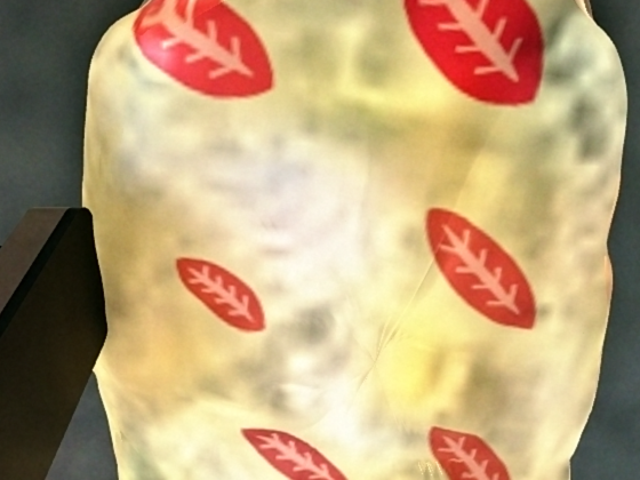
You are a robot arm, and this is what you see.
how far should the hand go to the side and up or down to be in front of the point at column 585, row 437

Right by 0.040 metres and down by 0.064 metres.

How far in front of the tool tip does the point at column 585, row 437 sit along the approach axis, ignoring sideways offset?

0.022 metres.

